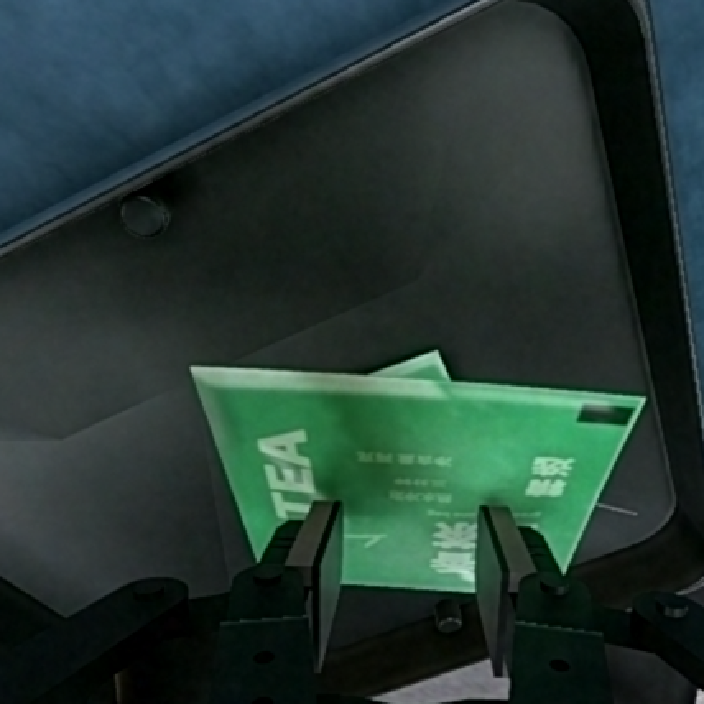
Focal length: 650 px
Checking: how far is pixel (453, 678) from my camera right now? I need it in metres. 1.831 metres
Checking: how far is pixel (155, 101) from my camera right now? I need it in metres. 0.188 metres
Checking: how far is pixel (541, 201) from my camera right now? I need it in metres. 0.202 metres
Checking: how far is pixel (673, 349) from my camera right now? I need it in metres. 0.210 metres
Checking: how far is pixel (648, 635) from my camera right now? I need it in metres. 0.094 metres
